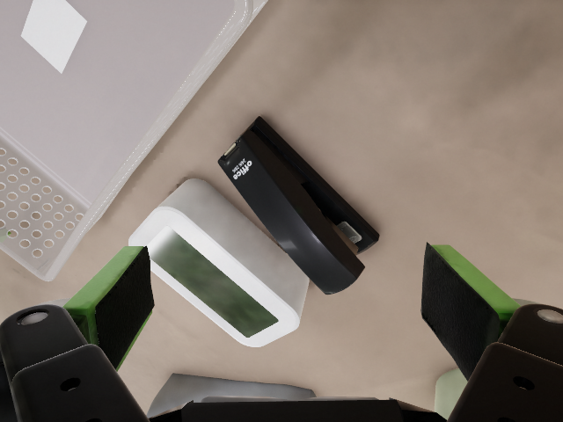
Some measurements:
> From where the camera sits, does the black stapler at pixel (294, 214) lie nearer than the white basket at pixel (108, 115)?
Yes.
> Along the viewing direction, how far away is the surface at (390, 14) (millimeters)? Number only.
198
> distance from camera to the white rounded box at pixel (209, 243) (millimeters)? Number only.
268
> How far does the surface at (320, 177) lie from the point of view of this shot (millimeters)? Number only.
261
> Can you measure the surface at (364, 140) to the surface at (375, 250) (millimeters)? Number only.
88
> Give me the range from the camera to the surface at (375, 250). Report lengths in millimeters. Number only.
286
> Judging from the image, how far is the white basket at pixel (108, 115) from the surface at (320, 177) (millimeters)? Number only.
165
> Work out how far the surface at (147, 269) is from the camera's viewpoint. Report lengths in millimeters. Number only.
115
